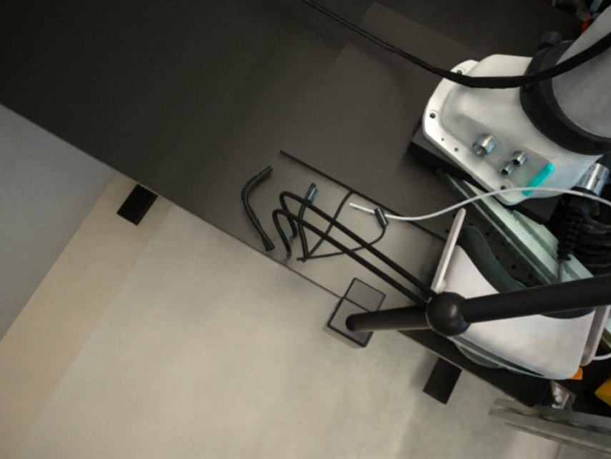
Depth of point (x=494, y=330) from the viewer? 47.3 cm
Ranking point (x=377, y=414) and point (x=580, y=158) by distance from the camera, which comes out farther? point (x=377, y=414)
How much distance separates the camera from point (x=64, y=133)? 67.6 cm
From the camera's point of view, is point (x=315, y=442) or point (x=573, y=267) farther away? point (x=315, y=442)
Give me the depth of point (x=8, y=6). 73.2 cm
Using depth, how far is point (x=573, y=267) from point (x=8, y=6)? 92.1 cm
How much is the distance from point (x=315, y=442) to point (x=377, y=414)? 18.2 cm
